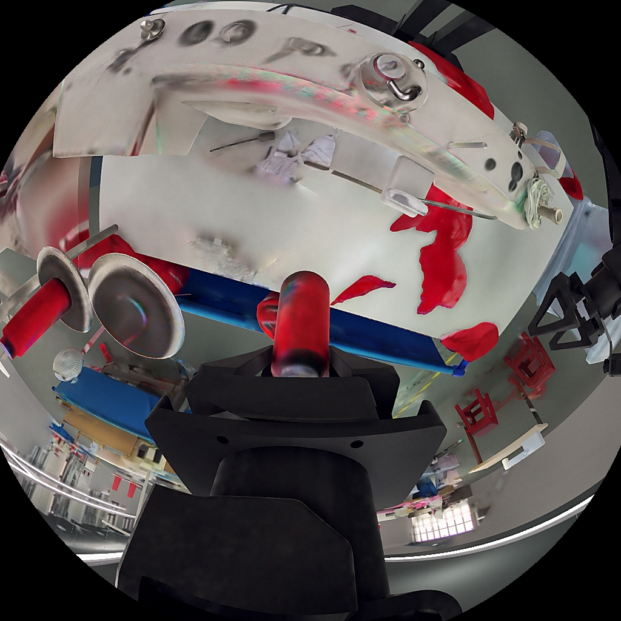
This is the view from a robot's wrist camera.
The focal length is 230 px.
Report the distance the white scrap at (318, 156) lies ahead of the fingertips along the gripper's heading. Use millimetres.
approximately 231mm

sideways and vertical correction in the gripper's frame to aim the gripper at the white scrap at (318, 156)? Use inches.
right: 0.8in, up: 8.0in

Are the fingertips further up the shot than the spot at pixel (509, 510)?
yes

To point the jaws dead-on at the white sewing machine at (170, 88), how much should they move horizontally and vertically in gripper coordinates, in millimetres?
left: 111mm, up: 224mm

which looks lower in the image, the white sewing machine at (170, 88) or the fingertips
the fingertips

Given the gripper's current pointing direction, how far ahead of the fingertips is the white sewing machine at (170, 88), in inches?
approximately 0.8in

